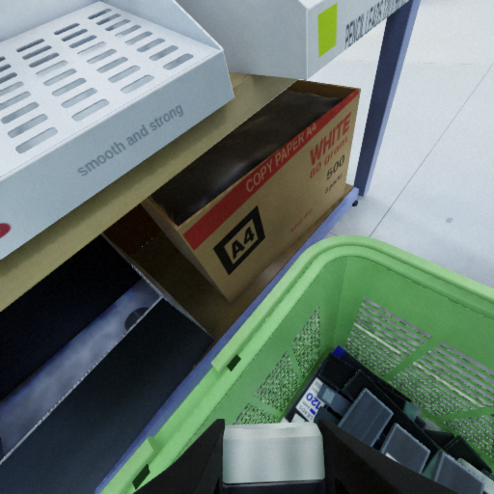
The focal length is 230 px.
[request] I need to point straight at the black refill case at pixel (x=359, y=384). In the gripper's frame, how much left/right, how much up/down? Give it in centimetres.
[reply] Right: 12.2cm; down: 8.8cm
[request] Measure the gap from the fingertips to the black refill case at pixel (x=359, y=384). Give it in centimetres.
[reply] Approx. 24.3cm
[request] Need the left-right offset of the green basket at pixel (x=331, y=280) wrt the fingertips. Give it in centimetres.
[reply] Right: 7.3cm
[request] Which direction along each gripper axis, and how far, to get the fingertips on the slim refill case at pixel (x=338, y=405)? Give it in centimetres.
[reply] Right: 9.8cm; down: 11.2cm; forward: 19.2cm
